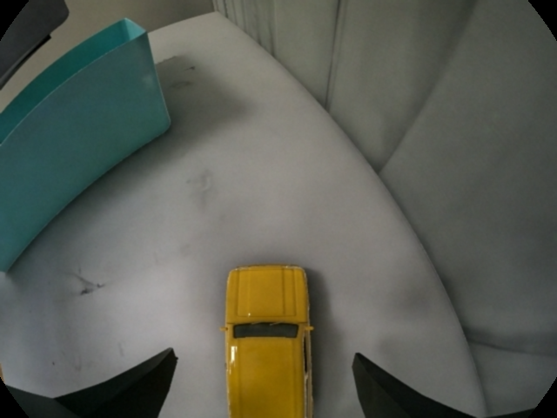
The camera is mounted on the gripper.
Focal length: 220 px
| range delta the spot at [239, 92] minus the yellow toy car located at [258, 354] | 6 inches |
| the turquoise storage box located at [72, 131]/the spot at [280, 92] farther from lens | the spot at [280, 92] |
| closer one (the spot at [93, 166], the spot at [453, 246]) | the spot at [453, 246] |
| deeper of the spot at [368, 172] and the spot at [365, 94] | the spot at [368, 172] |
